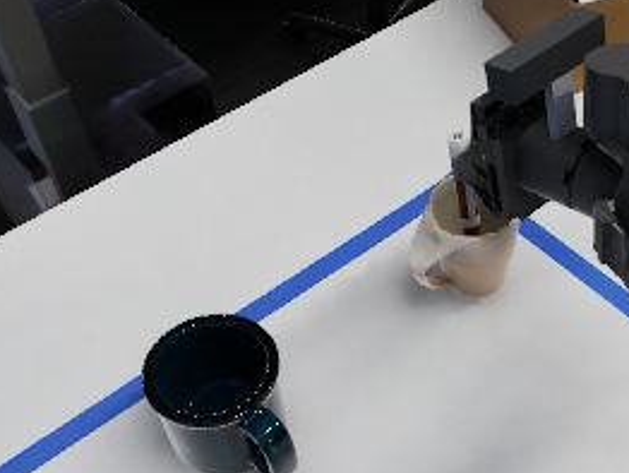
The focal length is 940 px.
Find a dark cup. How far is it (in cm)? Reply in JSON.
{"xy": [195, 399], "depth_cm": 79.2}
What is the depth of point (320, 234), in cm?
92.4
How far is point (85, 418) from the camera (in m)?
0.793
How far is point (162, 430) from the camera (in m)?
0.786
